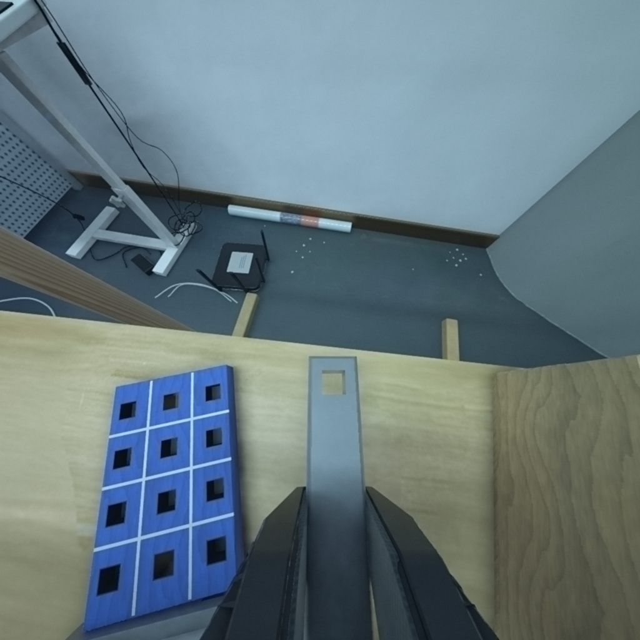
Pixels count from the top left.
point-to-point distance the board at pixel (145, 488)–the paper roll at pixel (244, 212): 1128 millimetres
the board at pixel (145, 488) distance from viewpoint: 97 millimetres
camera range to the paper roll at pixel (244, 212): 1005 millimetres
depth reading for the router at pixel (250, 267): 894 millimetres
range the spot at (94, 136) to the spot at (544, 166): 1697 millimetres
range to the spot at (597, 5): 408 millimetres
farther from camera (the laptop desk at pixel (27, 15) vs the spot at (151, 619)): the laptop desk at pixel (27, 15)
the router at pixel (250, 267)–the laptop desk at pixel (27, 15) distance: 678 millimetres
